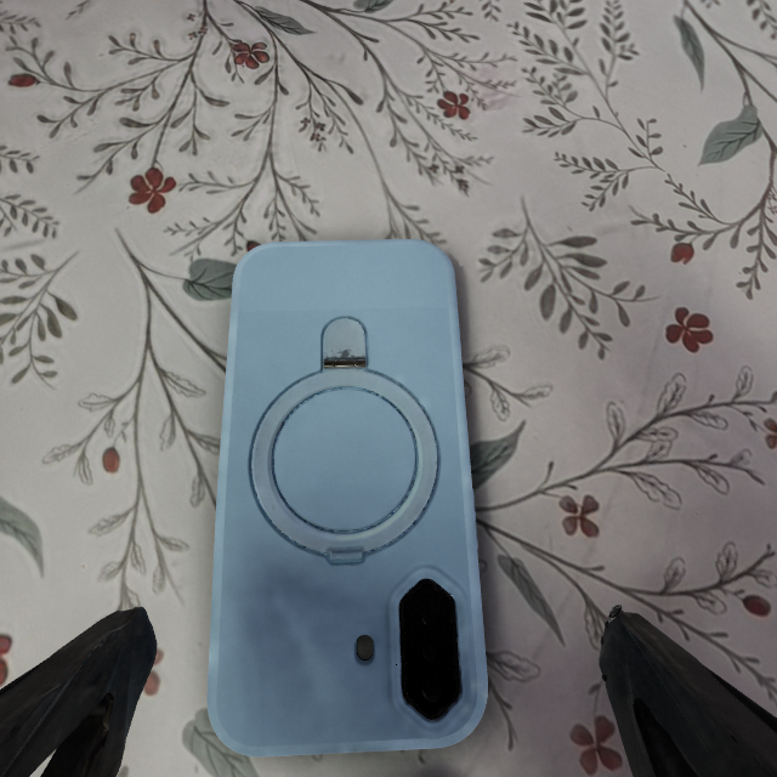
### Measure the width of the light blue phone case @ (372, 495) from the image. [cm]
7.4 centimetres

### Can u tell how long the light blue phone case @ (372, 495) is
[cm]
14.8 centimetres

